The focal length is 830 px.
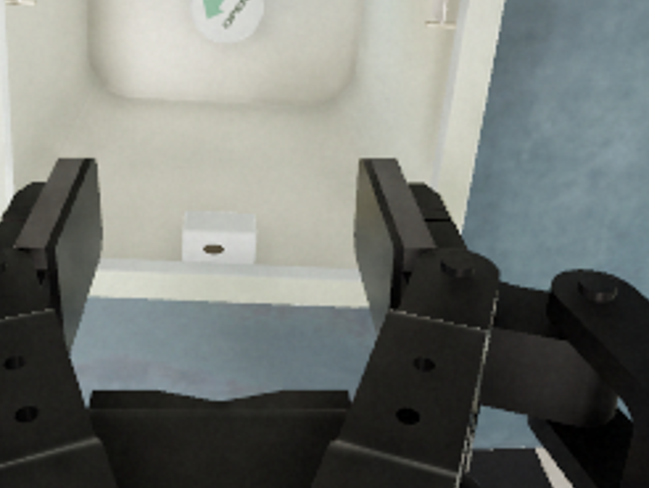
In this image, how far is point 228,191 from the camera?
307 mm

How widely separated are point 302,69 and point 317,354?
0.533ft

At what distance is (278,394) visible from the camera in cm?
10.2

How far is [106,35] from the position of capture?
1.184 feet

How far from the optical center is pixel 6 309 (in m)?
0.110

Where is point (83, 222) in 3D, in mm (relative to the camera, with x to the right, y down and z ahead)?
(-44, -4, 147)

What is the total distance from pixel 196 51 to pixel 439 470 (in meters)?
0.315

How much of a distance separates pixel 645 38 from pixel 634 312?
0.314m

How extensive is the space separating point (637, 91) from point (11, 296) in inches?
14.17

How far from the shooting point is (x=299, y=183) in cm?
31.9

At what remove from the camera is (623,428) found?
128 mm

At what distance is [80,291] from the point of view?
14.6cm

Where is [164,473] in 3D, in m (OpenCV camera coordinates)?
(-0.017, 0.024, 0.089)

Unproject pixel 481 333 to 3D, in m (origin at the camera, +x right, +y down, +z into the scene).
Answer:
(0.018, 0.010, 0.103)

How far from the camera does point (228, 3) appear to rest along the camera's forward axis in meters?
0.347

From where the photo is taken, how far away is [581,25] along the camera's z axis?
0.388 meters

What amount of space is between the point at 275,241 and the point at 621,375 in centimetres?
17.9
